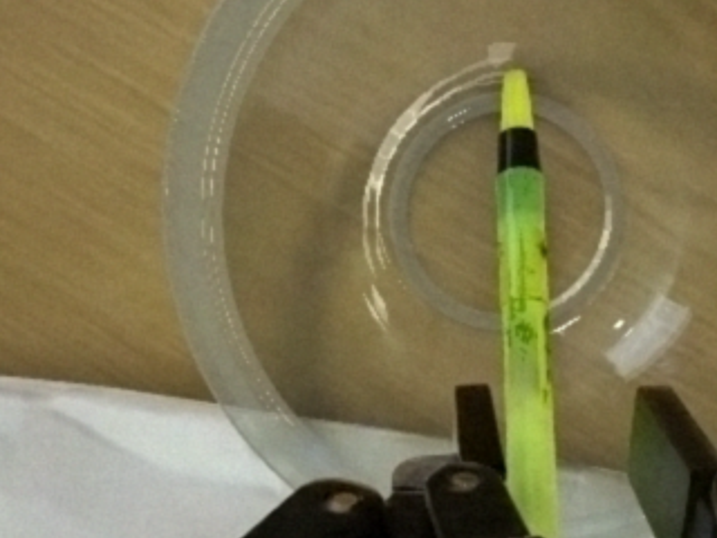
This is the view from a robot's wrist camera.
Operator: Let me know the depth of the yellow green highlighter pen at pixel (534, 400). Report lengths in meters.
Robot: 0.206 meters
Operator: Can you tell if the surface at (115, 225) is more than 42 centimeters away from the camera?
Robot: no
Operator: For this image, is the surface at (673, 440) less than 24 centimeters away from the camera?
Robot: yes
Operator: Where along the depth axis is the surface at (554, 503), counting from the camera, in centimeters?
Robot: 19.8 centimeters
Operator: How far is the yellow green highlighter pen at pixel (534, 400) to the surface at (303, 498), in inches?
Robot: 4.1 inches
